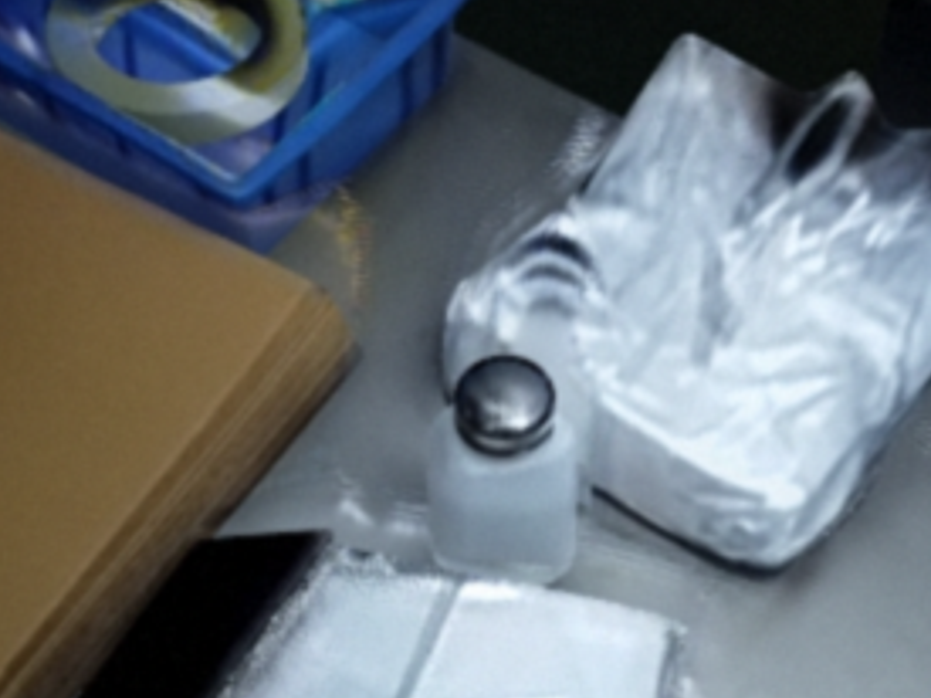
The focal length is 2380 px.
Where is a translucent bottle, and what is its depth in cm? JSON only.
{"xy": [519, 530], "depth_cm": 95.7}
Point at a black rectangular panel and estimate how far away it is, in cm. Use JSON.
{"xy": [184, 672], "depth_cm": 93.7}
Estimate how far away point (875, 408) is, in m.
1.020
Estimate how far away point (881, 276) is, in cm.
104.5
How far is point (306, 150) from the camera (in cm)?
105.3
